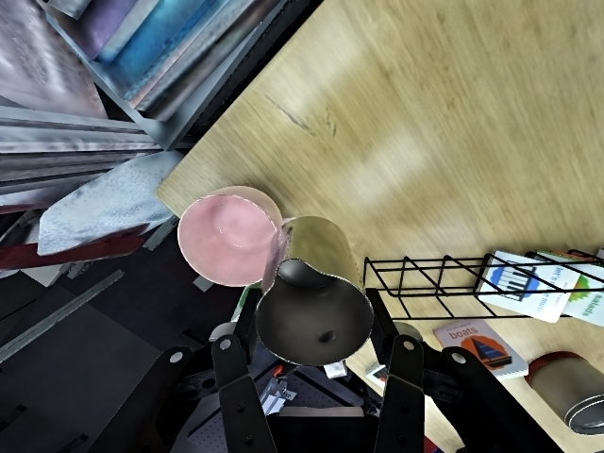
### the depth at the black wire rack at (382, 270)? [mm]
302

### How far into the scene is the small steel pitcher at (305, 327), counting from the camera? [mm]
158

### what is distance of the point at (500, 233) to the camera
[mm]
333

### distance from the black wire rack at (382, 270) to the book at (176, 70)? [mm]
372

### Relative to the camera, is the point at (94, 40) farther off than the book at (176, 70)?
no

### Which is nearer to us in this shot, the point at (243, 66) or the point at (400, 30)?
point at (400, 30)

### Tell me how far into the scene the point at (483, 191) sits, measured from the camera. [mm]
308

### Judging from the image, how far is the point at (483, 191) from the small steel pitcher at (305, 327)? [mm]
336

